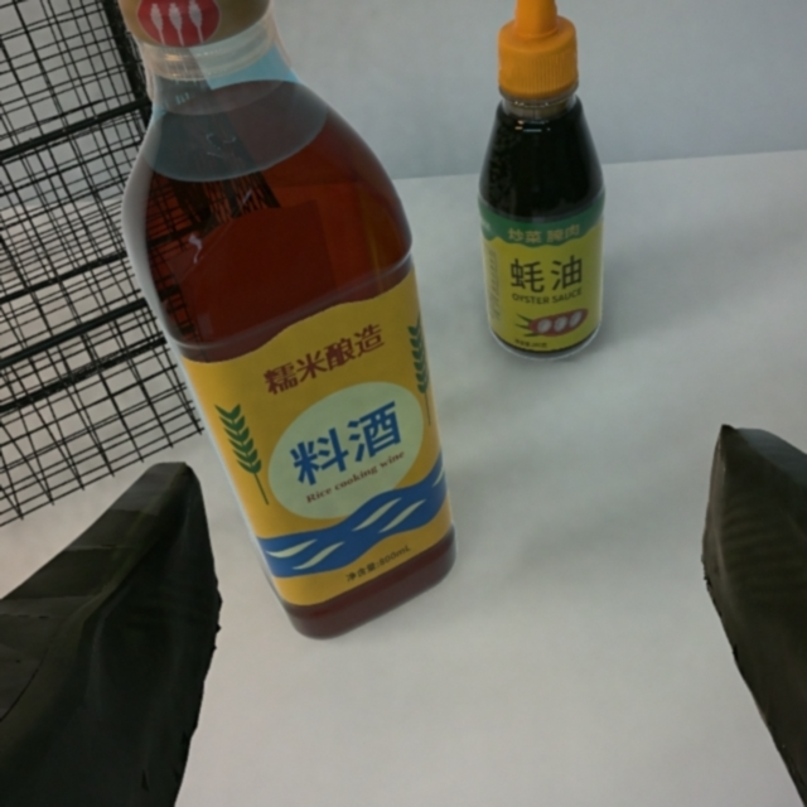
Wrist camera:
Projected onto the approach axis, the distance from the fingertips to the small dark seasoning bottle seen at column 554, row 212 comes to 0.291 m.
Distance from the claw tips to the brown cooking wine bottle seen at column 313, row 242 is estimated at 0.145 m.
Along the gripper's own axes, point column 332, row 730 is offset from the fingertips by 0.031 m left, 0.206 m down and 0.158 m forward.
The approach depth from the fingertips to point column 447, row 270 is about 0.394 m.
The forward offset of the black wire rack seen at column 29, row 352 from the gripper's fingertips along the tool axis is 0.203 m.
The forward distance from the fingertips along the gripper's axis to point column 579, row 763 is 0.138 m.
Going by the hand-eye camera, the hand must shift toward point column 579, row 763 down.
